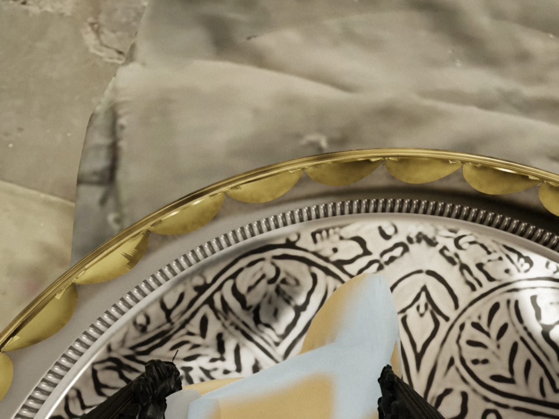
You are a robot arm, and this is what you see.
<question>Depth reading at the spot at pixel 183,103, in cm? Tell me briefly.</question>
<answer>Somewhere near 17.2 cm.</answer>
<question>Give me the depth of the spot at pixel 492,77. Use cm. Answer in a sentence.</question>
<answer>The camera is 20.1 cm from the spot at pixel 492,77.</answer>
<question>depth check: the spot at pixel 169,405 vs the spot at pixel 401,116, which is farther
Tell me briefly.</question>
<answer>the spot at pixel 401,116</answer>
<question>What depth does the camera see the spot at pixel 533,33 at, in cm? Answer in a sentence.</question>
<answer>That's 21.6 cm.</answer>
